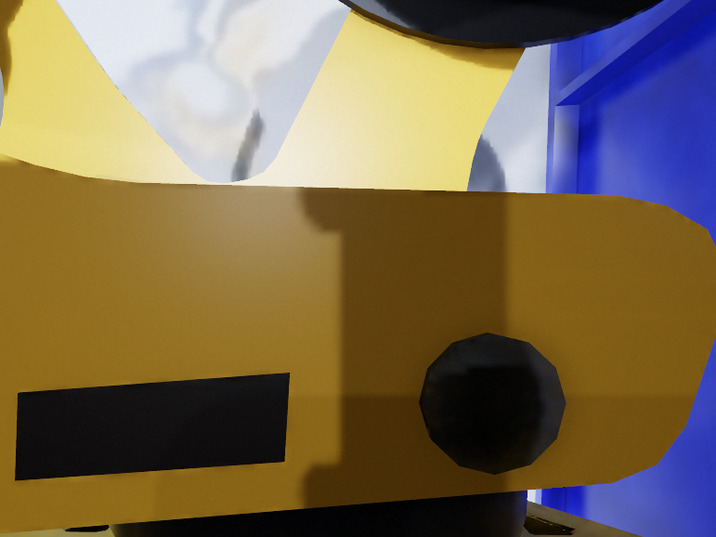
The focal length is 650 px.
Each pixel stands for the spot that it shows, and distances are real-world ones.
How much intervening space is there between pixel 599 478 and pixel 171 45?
0.332 m

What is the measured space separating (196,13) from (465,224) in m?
0.327

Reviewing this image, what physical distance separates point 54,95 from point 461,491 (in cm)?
9.1

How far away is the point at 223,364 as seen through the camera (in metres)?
0.036

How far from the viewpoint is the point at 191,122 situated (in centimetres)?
32.8

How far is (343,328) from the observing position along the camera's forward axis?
0.036 m

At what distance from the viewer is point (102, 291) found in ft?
0.117

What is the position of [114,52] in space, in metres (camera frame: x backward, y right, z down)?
(-0.325, -0.122, -0.107)

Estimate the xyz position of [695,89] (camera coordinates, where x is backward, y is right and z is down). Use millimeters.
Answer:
(-225, 105, -55)

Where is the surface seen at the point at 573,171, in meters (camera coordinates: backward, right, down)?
(-0.326, 0.100, -0.044)

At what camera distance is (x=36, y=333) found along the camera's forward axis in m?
0.035

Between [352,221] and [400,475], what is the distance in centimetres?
1.4

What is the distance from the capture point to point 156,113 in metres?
0.327

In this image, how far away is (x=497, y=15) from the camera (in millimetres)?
101

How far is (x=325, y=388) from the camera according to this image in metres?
0.036

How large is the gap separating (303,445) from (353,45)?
8.0cm

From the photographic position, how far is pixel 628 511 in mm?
257
